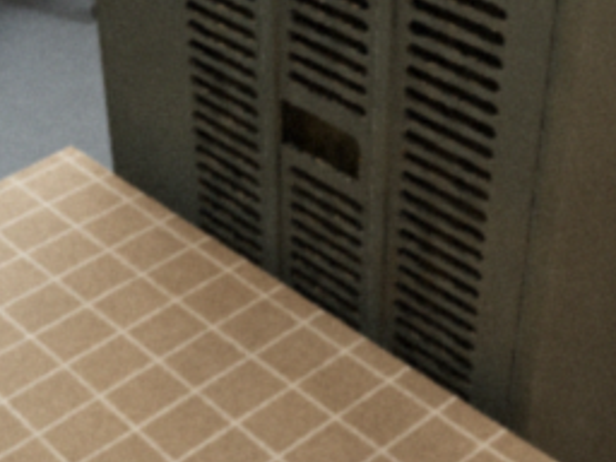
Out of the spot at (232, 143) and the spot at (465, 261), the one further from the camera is the spot at (232, 143).
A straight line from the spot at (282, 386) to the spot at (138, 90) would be 298 mm long.
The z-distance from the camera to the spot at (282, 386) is 865 mm.
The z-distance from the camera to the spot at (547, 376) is 873 mm.
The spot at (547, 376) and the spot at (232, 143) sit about 285 mm from each other.
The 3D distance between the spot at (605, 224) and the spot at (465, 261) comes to 89 mm.
